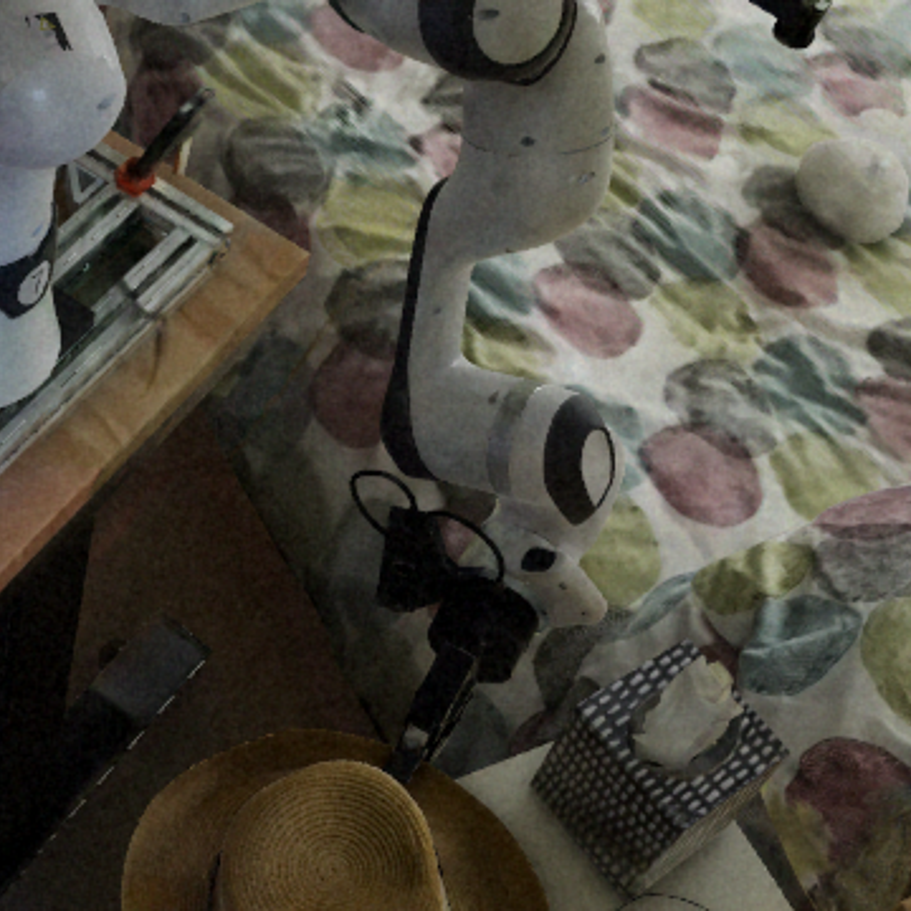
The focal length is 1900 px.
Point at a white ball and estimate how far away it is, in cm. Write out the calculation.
Position in the image: (861, 183)
Edge pixels: (797, 189), (908, 189)
Span in pixels = 908 − 797 = 111 px
True span ≈ 12.4 cm
Depth = focal length × true span ÷ span in pixels = 1900 × 12.4 ÷ 111 = 212.3 cm
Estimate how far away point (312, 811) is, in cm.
129.6
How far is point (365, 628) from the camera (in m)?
2.02
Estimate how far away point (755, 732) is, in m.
1.36
